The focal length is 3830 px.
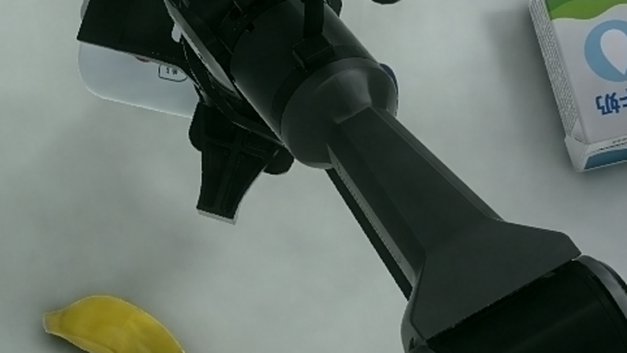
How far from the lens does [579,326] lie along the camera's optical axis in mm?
1634

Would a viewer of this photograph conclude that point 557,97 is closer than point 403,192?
No

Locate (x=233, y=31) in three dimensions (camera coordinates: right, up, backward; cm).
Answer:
(-3.7, 6.6, -176.3)

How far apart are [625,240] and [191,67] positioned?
347mm

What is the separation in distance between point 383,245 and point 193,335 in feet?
0.67

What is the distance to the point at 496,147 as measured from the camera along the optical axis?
214.6cm

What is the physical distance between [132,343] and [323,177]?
0.15 m

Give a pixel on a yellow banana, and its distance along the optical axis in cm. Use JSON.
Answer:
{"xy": [120, 322], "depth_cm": 206.4}

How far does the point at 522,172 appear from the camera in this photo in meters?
2.14

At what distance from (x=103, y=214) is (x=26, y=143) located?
6.0cm

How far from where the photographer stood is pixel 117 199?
2.12 metres

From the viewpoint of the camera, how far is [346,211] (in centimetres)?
212.7

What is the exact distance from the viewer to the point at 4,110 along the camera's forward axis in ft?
7.02

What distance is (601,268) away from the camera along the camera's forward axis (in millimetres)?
1647

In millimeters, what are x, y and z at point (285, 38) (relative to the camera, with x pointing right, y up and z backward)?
(-13, 63, -1743)

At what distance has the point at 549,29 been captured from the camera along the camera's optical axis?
7.005ft

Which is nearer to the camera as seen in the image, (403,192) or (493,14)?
(403,192)
